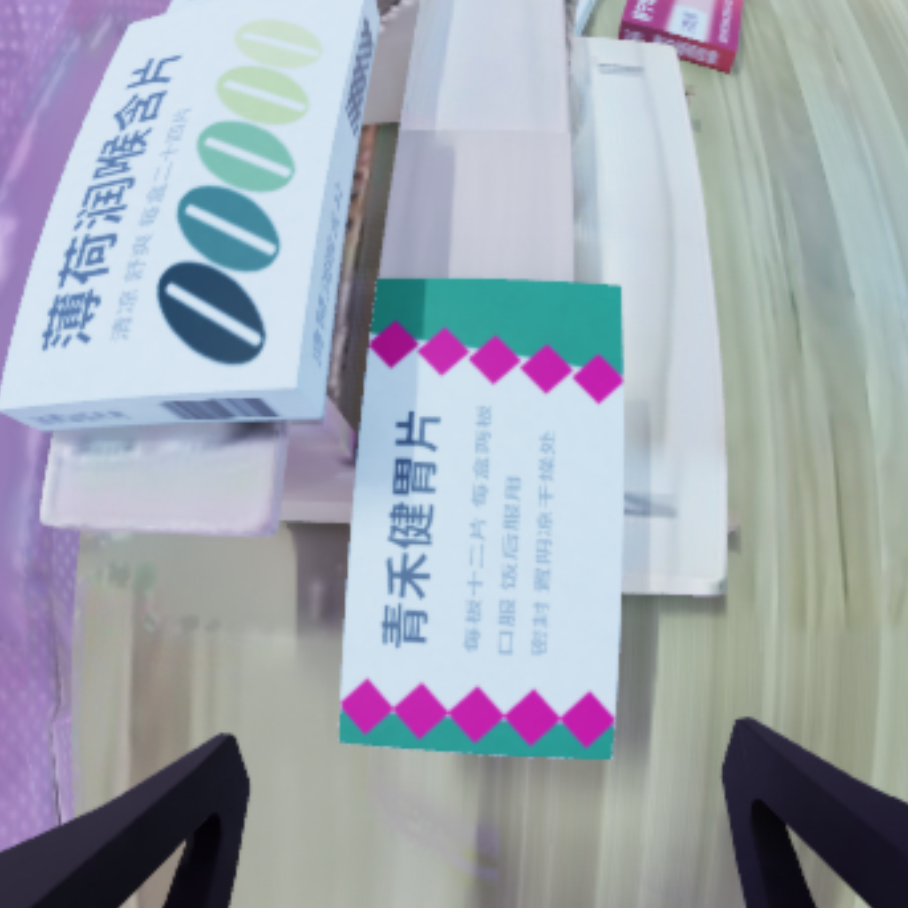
What is the remaining forward travel for the fingers to reach point x=354, y=688?
0.054 m

Forward gap along the gripper's axis between gripper tips and point x=481, y=234?
0.149 m

Could you tell me how far to the left or right point x=354, y=688 is from the fingers?
0.034 m to the left

Tool tip moves 0.06 m along its heading. Still short of point x=527, y=325 afterwards? Reply YES or NO.
YES

Could you work out how far sideways the hand must move to line up with point x=527, y=325?
0.012 m to the right

Give the horizontal offset in the image from the fingertips to point x=481, y=234.
0.001 m to the left

